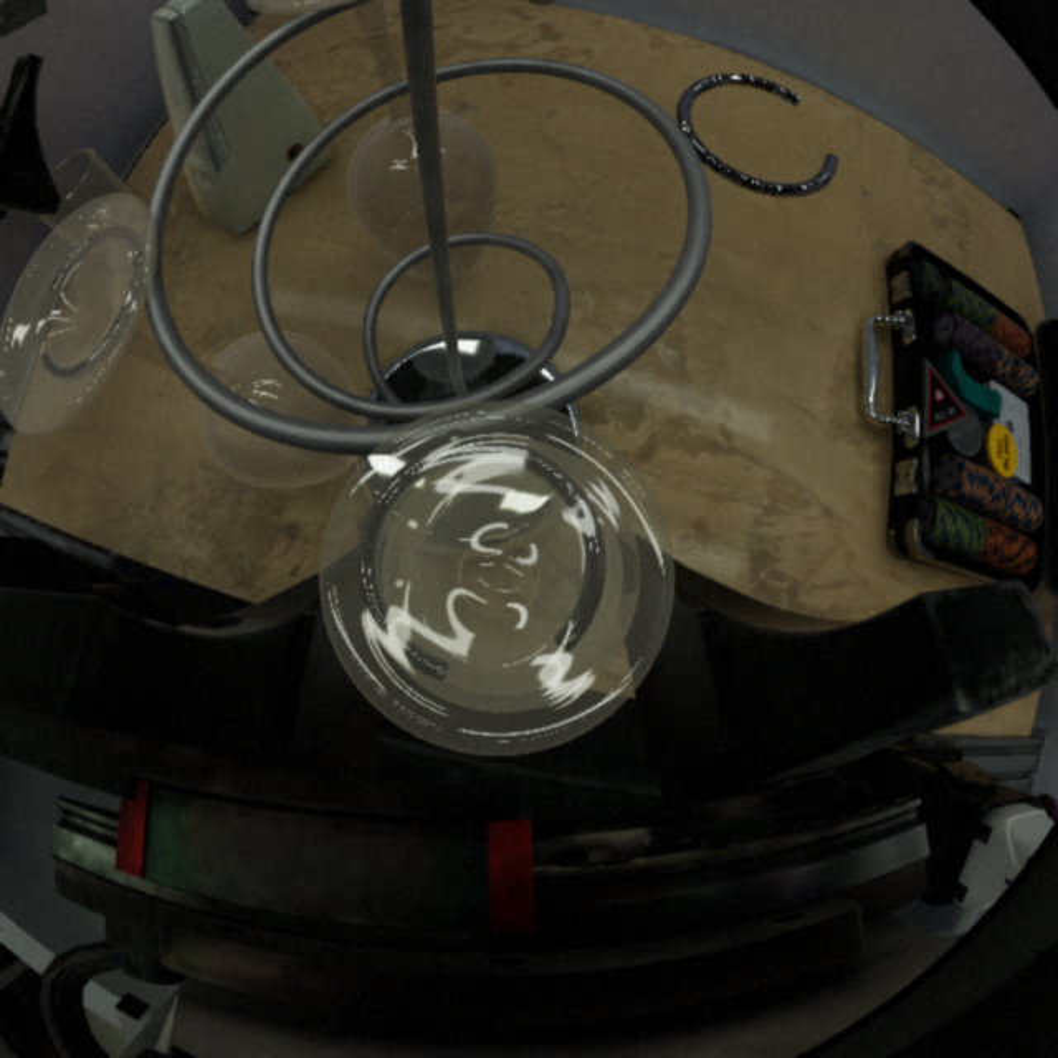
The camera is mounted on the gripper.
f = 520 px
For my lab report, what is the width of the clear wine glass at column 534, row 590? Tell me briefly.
The clear wine glass at column 534, row 590: about 5.5 centimetres.
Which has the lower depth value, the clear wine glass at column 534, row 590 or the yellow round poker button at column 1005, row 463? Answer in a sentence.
It looks like the clear wine glass is nearer.
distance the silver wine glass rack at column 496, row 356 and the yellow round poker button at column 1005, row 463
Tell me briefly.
Around 45.9 centimetres, point to point.
